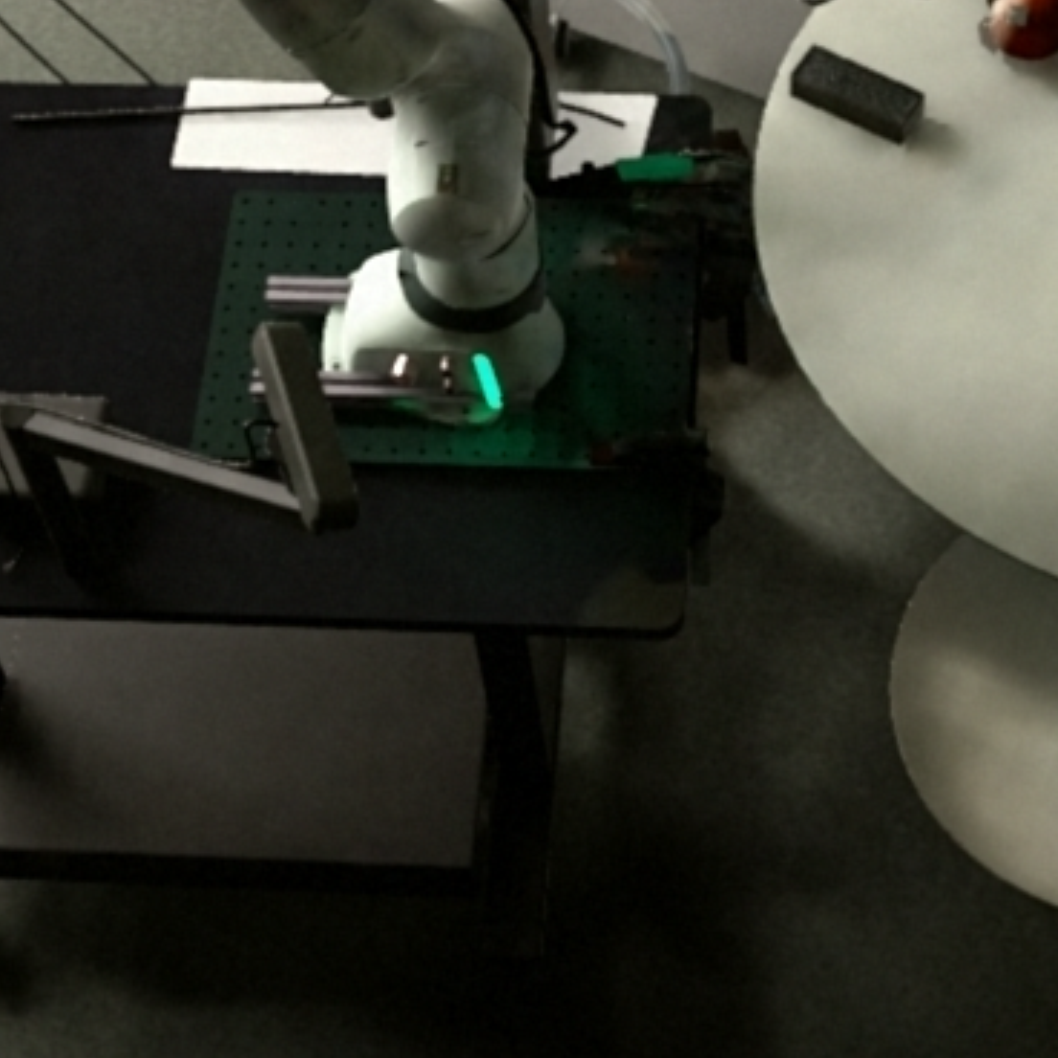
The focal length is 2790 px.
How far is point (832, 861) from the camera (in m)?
3.410
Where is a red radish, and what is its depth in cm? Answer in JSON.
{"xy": [1050, 21], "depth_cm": 264.9}
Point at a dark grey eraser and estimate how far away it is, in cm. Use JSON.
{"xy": [881, 93], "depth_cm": 266.2}
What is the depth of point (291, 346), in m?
1.992
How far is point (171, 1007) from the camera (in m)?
3.348
